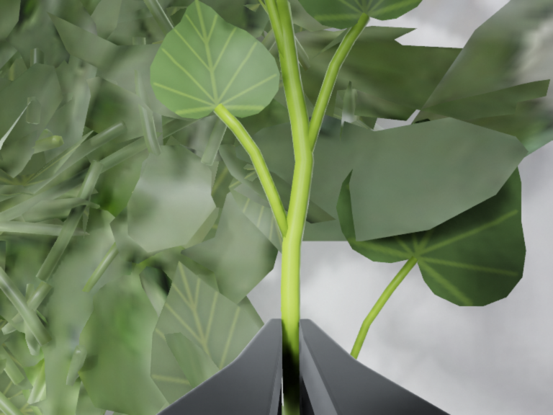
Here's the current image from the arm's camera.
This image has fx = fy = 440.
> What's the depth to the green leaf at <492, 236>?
6.5 inches.
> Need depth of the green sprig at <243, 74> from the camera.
4.3 inches.
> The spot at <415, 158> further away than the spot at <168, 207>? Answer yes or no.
No.
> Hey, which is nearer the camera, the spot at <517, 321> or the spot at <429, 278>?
The spot at <429, 278>.
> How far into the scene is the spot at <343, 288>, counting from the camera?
9.3 inches.
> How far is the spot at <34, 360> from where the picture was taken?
8.6 inches.
